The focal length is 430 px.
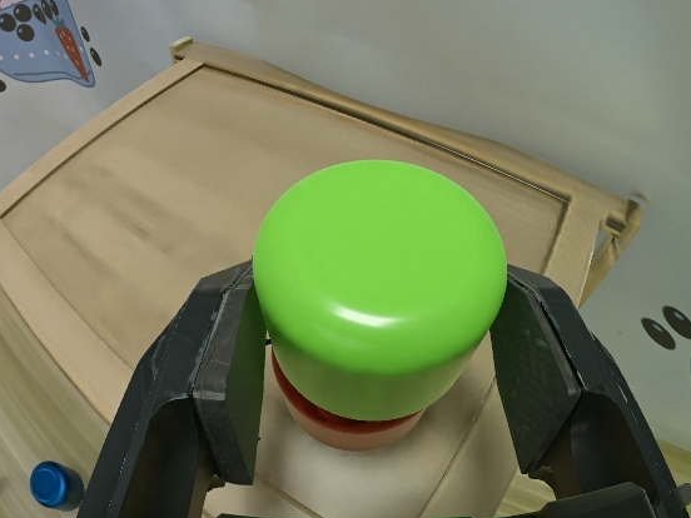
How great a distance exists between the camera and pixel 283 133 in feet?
0.758

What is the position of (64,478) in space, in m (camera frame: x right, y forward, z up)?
(-0.275, 0.326, -0.226)

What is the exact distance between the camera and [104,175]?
21.2 centimetres

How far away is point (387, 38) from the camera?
198mm

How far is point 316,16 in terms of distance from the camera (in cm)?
21.1

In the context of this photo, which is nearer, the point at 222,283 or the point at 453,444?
the point at 222,283

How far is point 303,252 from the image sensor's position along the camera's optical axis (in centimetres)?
7.7

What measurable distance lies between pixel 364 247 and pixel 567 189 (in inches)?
6.79

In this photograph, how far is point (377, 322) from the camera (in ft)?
0.226

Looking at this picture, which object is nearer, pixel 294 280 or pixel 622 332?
pixel 294 280

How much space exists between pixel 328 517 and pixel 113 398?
0.290 feet

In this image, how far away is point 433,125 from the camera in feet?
0.759

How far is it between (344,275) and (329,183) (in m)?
0.023

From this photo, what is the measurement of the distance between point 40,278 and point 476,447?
0.200 meters

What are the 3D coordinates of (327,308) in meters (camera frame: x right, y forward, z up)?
(-0.003, 0.070, -0.008)

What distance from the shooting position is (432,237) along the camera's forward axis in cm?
7.9

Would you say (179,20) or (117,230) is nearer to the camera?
(117,230)
